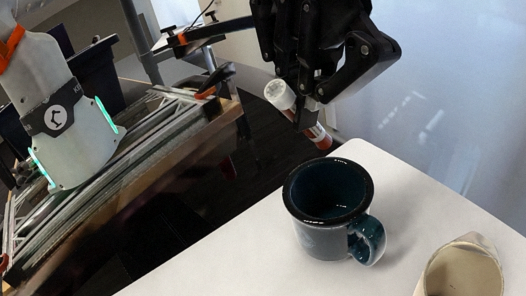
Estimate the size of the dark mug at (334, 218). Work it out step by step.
Physical span ~ 12.9 cm
Edge pixels: (319, 157), (344, 258)
Apparent span = sqrt((344 - 319)**2 + (258 - 157)**2) = 104 px
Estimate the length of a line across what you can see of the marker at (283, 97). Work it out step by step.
Physical span ~ 3.0 cm
Edge pixels: (267, 83), (296, 109)
Apparent span = sqrt((296 - 267)**2 + (109 - 83)**2) = 39 px
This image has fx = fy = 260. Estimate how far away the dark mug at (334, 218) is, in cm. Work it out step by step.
Distance = focal length * physical span / apparent span = 260 * 12.9 / 104 = 32.2 cm
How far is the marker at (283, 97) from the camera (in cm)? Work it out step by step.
Distance = focal length * physical span / apparent span = 260 * 3.0 / 39 = 20.0 cm
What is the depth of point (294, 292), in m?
0.288
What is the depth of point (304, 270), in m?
0.308
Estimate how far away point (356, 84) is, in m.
0.143
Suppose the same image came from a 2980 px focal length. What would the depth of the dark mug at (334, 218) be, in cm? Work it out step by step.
Distance = focal length * physical span / apparent span = 2980 * 12.9 / 104 = 369.6 cm
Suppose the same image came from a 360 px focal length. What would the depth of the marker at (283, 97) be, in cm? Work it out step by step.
Distance = focal length * physical span / apparent span = 360 * 3.0 / 39 = 27.7 cm
